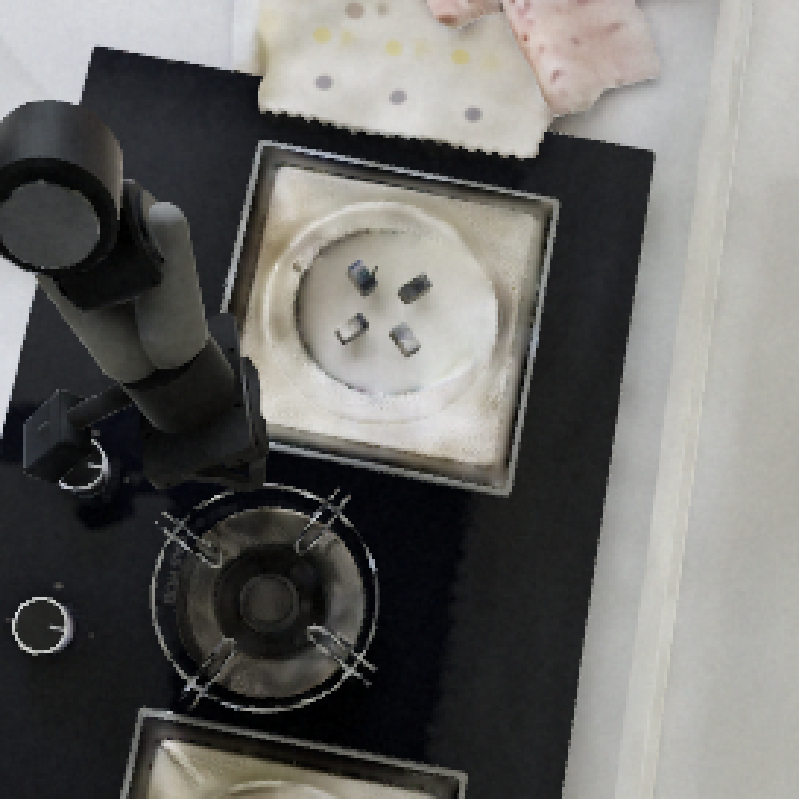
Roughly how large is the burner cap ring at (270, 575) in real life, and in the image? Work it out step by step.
True size ≈ 12.3 cm
Edges: (269, 509), (269, 696)
Size in pixels = 696 - 509 = 187 px
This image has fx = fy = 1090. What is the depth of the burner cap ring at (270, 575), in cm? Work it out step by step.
Distance = focal length × true size / size in pixels = 1090 × 12.3 / 187 = 71.7 cm
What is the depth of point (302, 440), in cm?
77.2
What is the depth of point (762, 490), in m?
0.636
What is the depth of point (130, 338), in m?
0.578
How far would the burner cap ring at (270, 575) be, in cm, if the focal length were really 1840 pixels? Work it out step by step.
Distance = focal length × true size / size in pixels = 1840 × 12.3 / 187 = 121.0 cm
